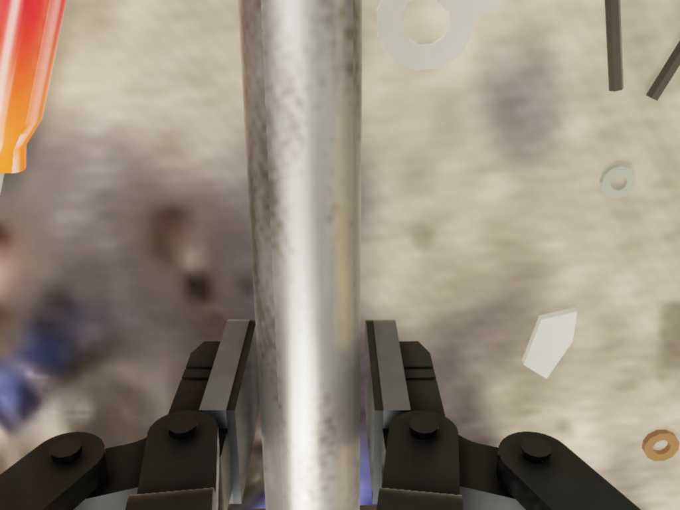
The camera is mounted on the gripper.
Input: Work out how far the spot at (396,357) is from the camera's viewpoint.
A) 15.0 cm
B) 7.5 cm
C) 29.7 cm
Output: A) 15.0 cm
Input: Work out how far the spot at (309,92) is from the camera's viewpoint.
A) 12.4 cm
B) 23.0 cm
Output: A) 12.4 cm
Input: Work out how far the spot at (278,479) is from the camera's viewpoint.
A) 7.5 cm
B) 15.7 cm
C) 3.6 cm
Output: B) 15.7 cm
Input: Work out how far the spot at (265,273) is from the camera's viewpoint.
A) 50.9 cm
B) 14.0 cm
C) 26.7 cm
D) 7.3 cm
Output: B) 14.0 cm
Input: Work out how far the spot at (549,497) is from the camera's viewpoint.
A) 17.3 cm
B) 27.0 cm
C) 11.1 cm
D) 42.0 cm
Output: C) 11.1 cm
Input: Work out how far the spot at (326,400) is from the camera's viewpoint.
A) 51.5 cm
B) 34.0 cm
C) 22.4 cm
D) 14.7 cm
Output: D) 14.7 cm
